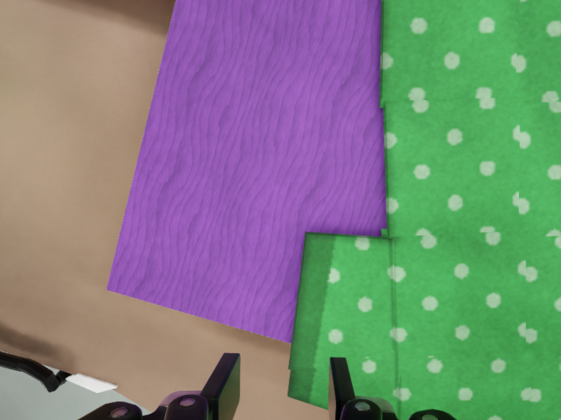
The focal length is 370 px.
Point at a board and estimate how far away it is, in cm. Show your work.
Pixel: (311, 116)
Edges: (149, 110), (385, 166)
Size in pixels = √((385 - 149)² + (166 - 110)²) = 243 px
True size ≈ 13.7 cm
Distance from the camera = focal length × true size / size in pixels = 370 × 13.7 / 243 = 20.9 cm
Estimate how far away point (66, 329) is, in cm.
31.7
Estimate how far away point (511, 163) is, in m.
0.205
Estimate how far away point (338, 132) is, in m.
0.210
